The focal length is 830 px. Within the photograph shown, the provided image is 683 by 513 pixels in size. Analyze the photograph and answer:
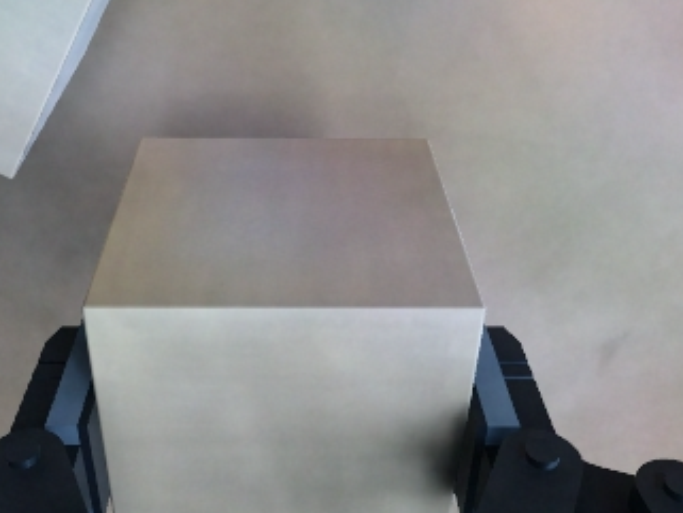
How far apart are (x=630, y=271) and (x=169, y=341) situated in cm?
15.2

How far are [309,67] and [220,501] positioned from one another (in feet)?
0.337

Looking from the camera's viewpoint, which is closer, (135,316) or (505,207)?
(135,316)

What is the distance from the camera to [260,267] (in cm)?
13.1

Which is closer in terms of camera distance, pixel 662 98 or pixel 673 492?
pixel 673 492

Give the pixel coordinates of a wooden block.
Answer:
(343, 352)

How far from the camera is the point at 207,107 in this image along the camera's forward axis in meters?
0.200

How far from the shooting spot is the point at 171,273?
0.129 meters

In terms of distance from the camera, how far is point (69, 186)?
21.2 centimetres

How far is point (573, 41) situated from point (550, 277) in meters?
0.068

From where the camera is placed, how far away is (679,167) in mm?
215

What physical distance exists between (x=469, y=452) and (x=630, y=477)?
0.024 meters

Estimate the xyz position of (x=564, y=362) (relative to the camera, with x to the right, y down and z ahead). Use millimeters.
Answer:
(67, 32, 253)

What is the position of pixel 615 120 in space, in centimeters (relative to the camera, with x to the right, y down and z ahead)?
(6.7, -3.3, 20.7)

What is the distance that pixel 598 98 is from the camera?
0.204 metres

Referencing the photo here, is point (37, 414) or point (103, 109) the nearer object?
point (37, 414)

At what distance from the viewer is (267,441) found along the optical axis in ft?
0.449

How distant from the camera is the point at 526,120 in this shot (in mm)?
206
